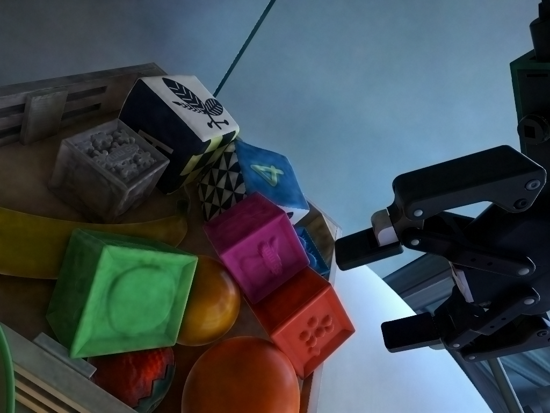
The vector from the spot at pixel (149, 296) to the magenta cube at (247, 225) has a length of 8.0 cm.
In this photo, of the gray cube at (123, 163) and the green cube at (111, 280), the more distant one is the gray cube.
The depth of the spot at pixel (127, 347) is 15.2 cm.
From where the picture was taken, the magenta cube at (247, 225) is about 21.1 cm away.
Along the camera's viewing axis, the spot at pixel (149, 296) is 15.8 cm out.
